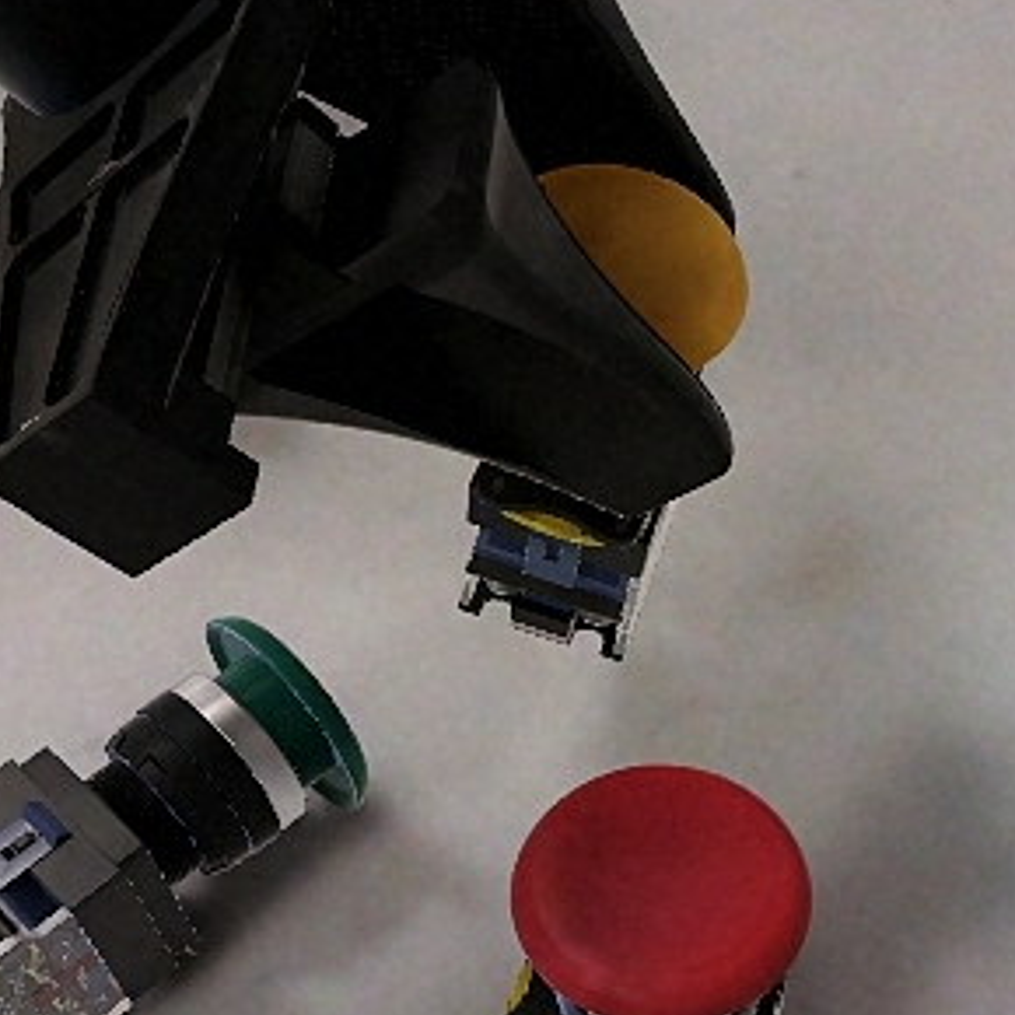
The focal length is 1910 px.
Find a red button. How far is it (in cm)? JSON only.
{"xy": [691, 978], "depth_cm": 23.2}
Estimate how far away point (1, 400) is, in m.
0.191
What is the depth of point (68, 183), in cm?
21.1
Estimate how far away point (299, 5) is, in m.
0.195
